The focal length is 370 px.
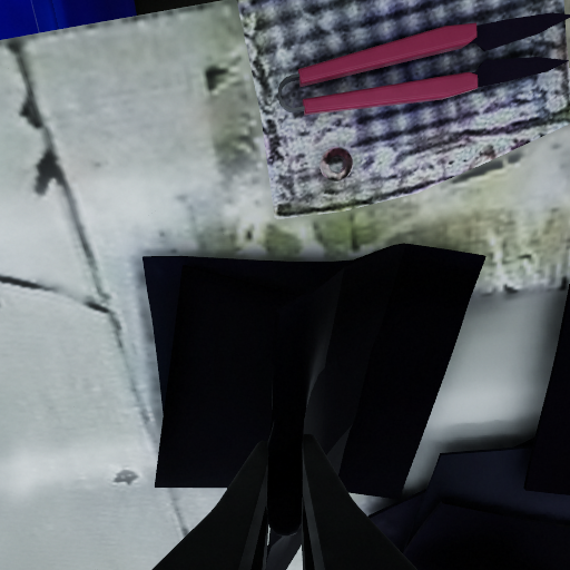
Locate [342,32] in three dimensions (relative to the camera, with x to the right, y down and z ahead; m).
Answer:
(0.021, -0.093, 0.138)

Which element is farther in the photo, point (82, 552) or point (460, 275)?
point (82, 552)

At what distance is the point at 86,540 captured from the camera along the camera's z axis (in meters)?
0.225

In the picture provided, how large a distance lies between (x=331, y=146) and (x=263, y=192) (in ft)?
0.110

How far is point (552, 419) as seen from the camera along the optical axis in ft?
0.580

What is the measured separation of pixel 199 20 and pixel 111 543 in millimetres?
281

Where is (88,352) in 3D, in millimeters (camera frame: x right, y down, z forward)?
(-97, 33, 184)

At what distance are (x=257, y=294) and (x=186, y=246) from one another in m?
0.039

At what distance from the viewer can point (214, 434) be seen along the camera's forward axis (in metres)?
0.185

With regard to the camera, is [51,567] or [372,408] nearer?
[372,408]

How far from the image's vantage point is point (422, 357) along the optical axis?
0.169 meters

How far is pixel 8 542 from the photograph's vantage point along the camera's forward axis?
0.740 feet

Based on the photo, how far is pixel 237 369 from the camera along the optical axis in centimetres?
17.3

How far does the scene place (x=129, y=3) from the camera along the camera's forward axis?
2.404 feet

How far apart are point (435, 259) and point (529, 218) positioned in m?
0.049

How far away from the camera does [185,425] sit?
7.21 inches

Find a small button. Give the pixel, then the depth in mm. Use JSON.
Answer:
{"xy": [342, 160], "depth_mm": 150}

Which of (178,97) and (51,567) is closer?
(178,97)
